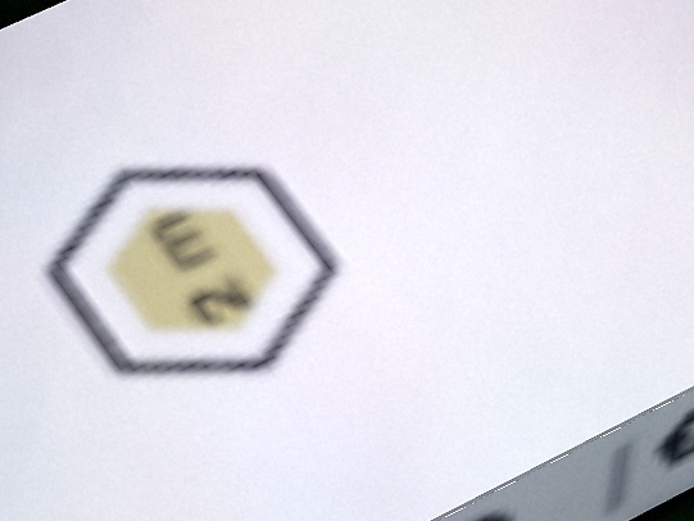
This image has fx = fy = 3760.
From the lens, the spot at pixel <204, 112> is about 56.3 centimetres away.
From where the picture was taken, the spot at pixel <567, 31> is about 57.5 centimetres away.
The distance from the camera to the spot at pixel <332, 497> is 52.3 centimetres.
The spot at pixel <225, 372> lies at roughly 53.5 centimetres from the camera.
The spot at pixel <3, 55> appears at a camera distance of 56.9 centimetres.
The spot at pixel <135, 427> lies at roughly 52.9 centimetres from the camera.
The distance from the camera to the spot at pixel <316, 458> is 52.6 centimetres.
